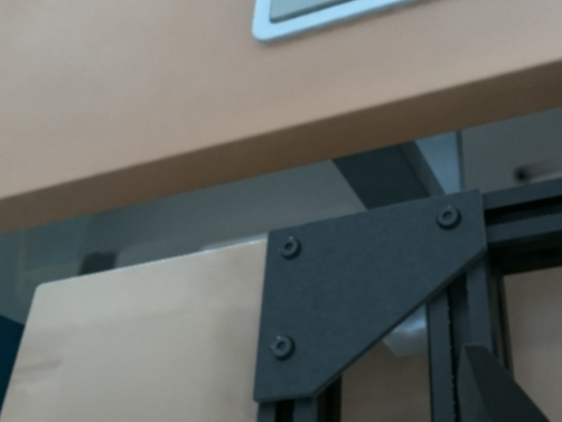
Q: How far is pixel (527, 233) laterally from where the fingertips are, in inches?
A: Compared with the fingertips, pixel (527, 233) sits off to the side by 3.3 in right.
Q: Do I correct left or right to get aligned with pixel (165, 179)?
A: From the hand's current position, pixel (165, 179) is to the left.
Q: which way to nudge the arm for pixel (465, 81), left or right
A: Relative to the gripper, pixel (465, 81) is on the right.
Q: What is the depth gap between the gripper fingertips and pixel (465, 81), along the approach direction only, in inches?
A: To be level with pixel (465, 81), the gripper must still advance 7.2 in.
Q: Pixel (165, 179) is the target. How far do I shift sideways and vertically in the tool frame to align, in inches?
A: To line the gripper up with pixel (165, 179) in its own frame, it should move 1.6 in left and 4.1 in down.
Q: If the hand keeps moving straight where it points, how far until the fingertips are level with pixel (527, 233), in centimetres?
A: Looking down the gripper's axis, the fingertips are behind pixel (527, 233) by 10.2 cm.
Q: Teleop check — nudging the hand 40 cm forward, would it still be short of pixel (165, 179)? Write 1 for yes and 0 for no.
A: 0
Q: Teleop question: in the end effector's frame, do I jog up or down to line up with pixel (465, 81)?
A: In the end effector's frame, pointing straight at pixel (465, 81) requires the gripper to move down.
